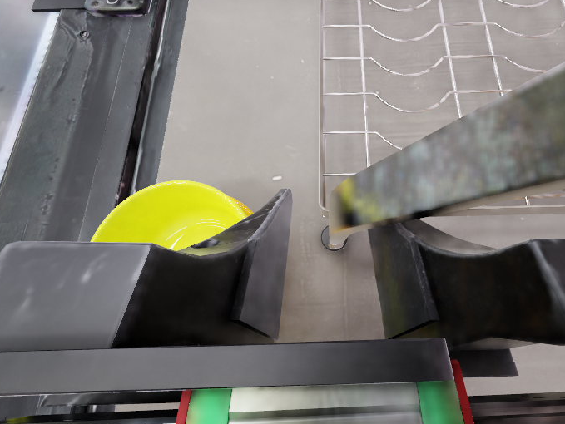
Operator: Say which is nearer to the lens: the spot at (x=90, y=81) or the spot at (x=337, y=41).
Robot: The spot at (x=337, y=41)
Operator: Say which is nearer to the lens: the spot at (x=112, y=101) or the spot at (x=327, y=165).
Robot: The spot at (x=327, y=165)
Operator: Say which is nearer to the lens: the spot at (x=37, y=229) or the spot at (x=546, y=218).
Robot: The spot at (x=546, y=218)
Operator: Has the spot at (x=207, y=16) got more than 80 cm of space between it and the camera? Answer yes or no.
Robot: No
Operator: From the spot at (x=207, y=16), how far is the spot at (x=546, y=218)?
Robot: Around 44 cm
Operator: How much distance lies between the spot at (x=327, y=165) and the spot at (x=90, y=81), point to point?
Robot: Around 28 cm
